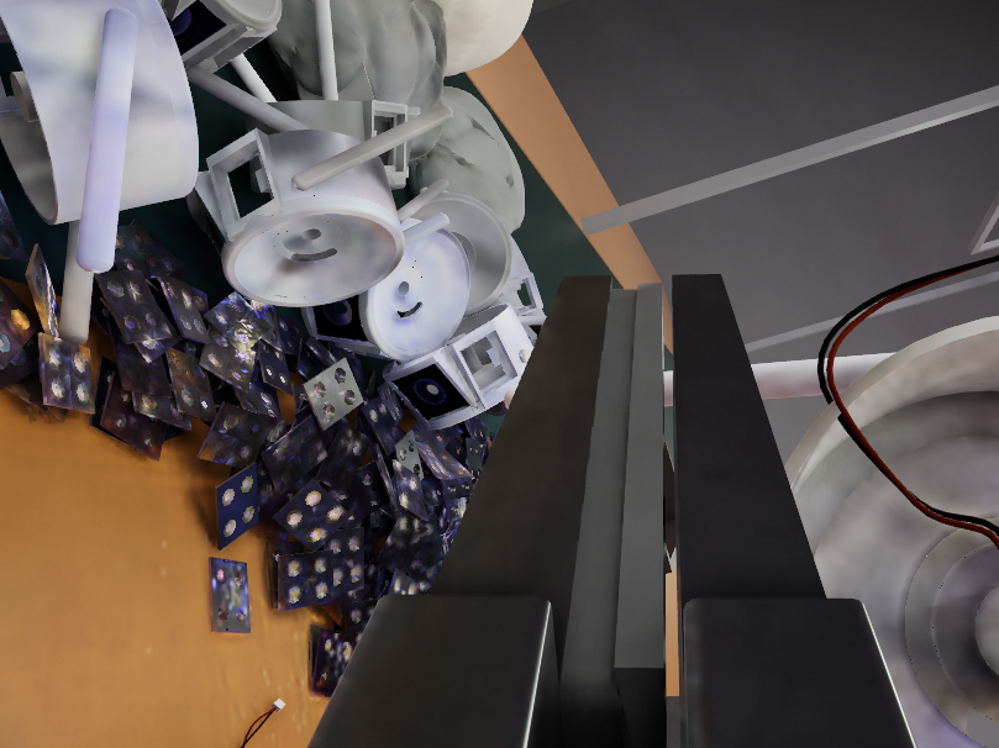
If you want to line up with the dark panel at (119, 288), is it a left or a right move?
Left.
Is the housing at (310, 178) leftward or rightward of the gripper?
Left.
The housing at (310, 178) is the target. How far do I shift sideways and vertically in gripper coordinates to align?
Left: 17.4 cm; down: 9.2 cm.
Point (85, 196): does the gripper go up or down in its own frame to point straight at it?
Down.
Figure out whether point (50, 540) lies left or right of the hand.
Left.
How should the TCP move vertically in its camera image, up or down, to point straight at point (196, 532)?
Down.
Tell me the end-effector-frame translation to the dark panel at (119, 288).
Left: 24.2 cm; down: 12.4 cm; forward: 29.3 cm.
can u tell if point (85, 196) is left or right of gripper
Left.
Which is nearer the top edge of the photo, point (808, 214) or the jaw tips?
Point (808, 214).
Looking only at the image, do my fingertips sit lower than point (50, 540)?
No.
